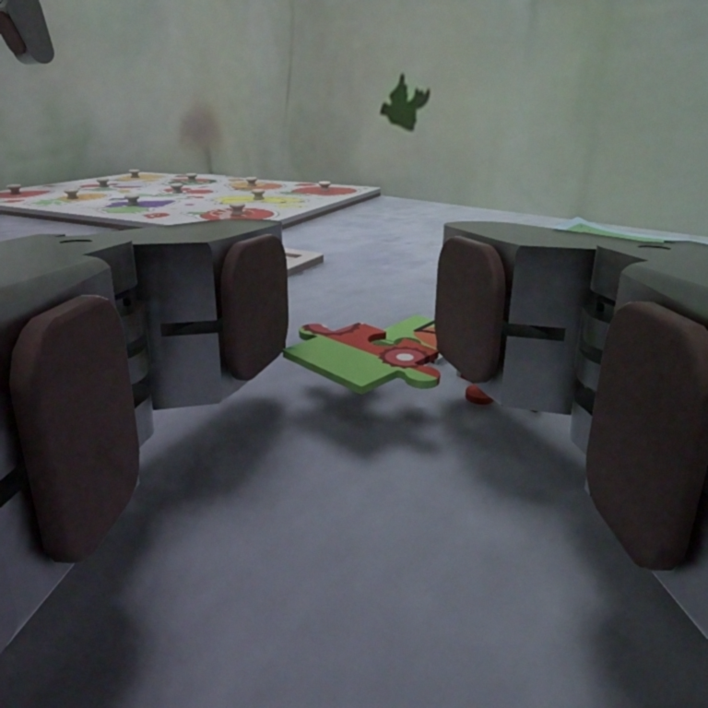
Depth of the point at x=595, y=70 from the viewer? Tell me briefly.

Depth: 39.4 centimeters.

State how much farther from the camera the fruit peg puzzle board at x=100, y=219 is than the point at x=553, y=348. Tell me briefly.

My estimate is 27.2 centimeters.

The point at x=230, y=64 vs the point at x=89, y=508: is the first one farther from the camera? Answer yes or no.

Yes

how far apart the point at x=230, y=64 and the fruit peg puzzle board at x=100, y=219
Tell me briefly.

I get 36.1 centimeters.

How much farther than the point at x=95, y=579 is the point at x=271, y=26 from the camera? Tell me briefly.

48.0 centimeters.

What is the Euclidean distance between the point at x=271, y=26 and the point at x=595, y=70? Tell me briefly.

About 34.9 centimeters.

